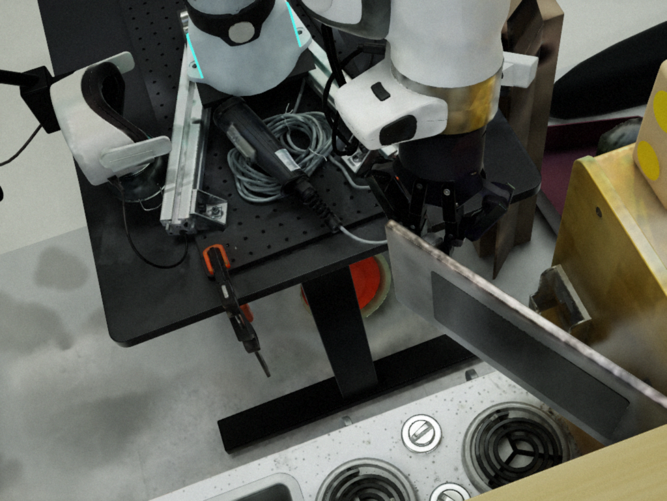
Range to the grey cable at (274, 126)? Answer: About 1119 millimeters
What is the depth separation between the white headset at (91, 132) and pixel (556, 108), the farther of the two? Answer: About 928 millimeters
Based on this photo, what's the distance between the white headset at (91, 132) and the microwave door at (587, 383)? Answer: About 657 millimeters
The microwave door at (587, 383) — depth? Answer: About 685 millimeters
Q: distance between the grey cable at (274, 126) and pixel (25, 34)? Answer: About 1587 millimeters
How much extra depth does pixel (357, 396) have over pixel (600, 410)? Answer: About 936 millimeters
distance camera pixel (150, 184) Answer: About 1112 millimeters
